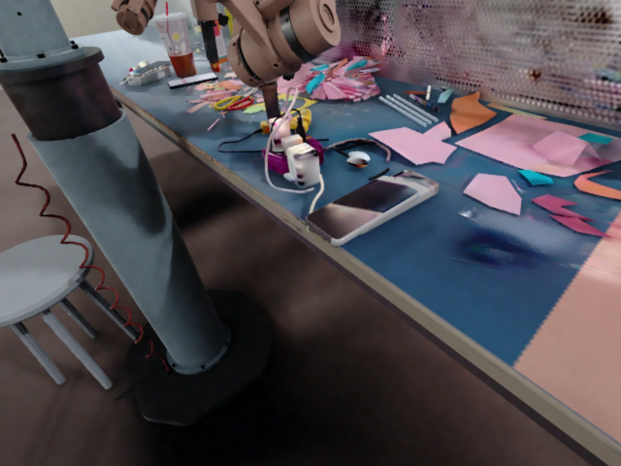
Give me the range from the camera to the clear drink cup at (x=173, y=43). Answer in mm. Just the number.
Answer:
1146
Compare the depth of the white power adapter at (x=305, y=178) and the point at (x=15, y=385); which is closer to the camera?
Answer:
white power adapter at (x=305, y=178)
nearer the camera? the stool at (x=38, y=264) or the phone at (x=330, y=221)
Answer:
phone
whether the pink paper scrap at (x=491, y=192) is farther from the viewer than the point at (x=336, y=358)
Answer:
No.
